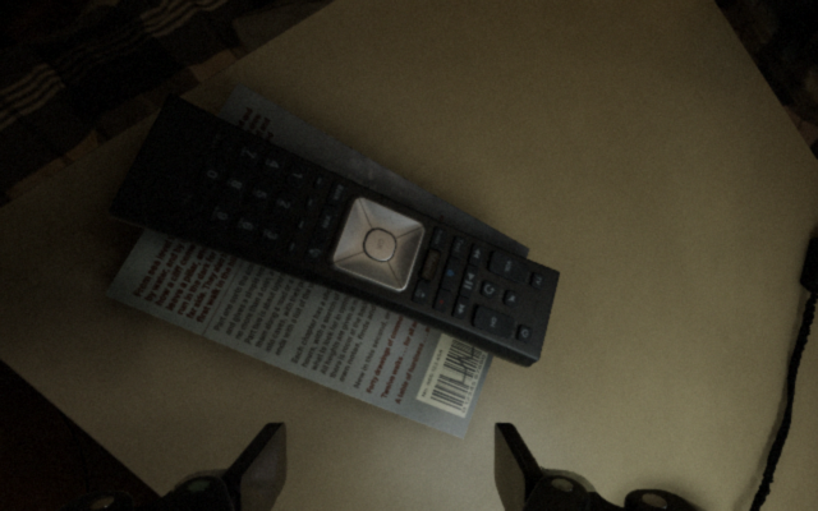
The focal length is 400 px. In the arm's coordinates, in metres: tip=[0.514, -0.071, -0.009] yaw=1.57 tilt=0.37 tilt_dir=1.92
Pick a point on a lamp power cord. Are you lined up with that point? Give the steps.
Lamp power cord: pixel (804, 328)
Going straight down, the gripper lands at: (351, 397)
Gap right in the picture ≈ 0.389 m
Gap up in the picture ≈ 0.029 m
Picture right, in the arm's axes = (cos(yaw), sin(yaw)) = (cos(1.57), sin(1.57)) = (0.001, 1.000)
Picture up, in the arm's axes = (-sin(yaw), cos(yaw)) = (-1.000, 0.001)
Move = gap right × picture right + gap up × picture up = 0.389 × (0.001, 1.000) + 0.029 × (-1.000, 0.001) = (-0.029, 0.389) m
Target = tip + move = (0.514, -0.071) + (-0.029, 0.389) = (0.485, 0.318) m
Distance to move = √((-0.029)² + 0.389²) = 0.390 m
Lined up (within 0.02 m)? 0.390 ≥ 0.02, so no
